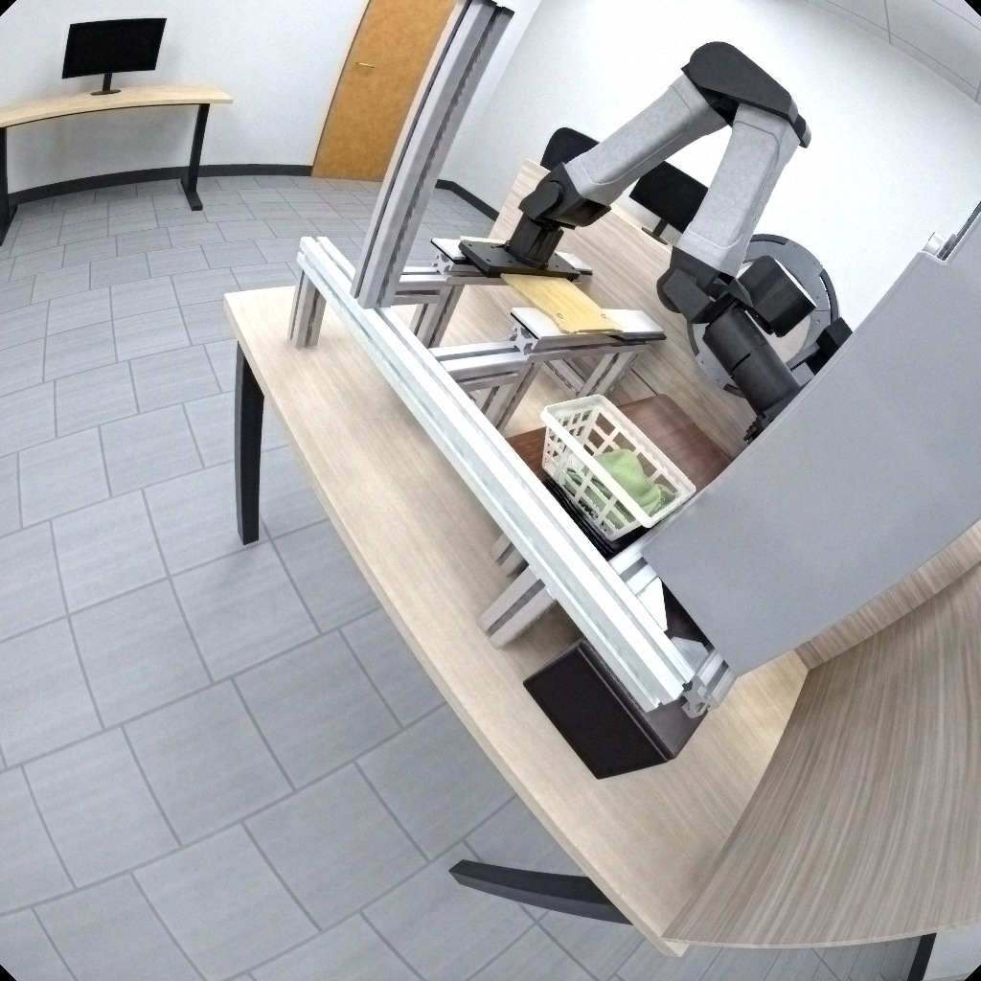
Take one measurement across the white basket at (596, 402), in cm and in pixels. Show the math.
True size: about 14.7 cm
Edge pixels: (552, 404), (659, 521)
Size in pixels = sqrt((659 - 552)^2 + (521 - 404)^2) = 159 px
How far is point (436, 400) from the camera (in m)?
0.42
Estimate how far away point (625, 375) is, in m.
0.77
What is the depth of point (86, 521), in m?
0.95
